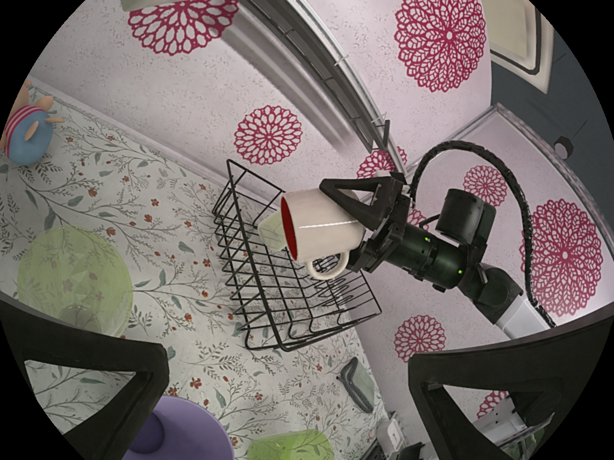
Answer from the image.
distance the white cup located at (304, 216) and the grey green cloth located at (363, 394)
They're about 48.3 cm apart.
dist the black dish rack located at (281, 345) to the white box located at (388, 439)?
I'd say 47.9 cm.
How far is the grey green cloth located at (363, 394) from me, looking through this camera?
It's 42.2 cm away.
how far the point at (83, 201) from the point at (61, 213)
Roughly 4.2 cm.
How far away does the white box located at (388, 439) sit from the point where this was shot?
34.3 cm, roughly.
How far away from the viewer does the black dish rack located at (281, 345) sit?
I'd estimate 21.5 cm.
